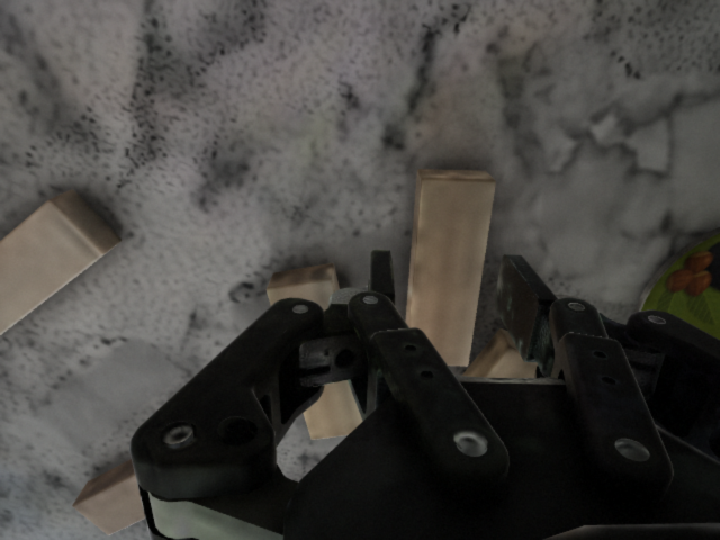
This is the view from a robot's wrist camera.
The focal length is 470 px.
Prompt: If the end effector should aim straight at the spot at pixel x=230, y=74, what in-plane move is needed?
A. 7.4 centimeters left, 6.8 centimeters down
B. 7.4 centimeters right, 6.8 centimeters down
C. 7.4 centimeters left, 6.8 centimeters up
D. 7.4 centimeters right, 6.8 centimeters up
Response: C.

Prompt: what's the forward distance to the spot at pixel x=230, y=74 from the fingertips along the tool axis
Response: 1.2 centimeters.

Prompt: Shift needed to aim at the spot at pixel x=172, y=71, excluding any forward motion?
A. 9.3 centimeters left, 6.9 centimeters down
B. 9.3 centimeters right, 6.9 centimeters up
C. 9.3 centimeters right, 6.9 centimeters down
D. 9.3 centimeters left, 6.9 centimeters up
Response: D.

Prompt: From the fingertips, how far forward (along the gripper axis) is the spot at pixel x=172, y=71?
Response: 1.2 centimeters.

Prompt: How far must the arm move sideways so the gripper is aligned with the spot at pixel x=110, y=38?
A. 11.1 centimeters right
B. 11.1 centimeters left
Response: B.

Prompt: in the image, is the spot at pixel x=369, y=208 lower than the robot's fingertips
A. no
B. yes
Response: A.

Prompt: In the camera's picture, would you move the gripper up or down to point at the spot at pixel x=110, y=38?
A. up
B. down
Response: A.

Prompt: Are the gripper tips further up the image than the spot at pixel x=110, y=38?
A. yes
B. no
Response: B.

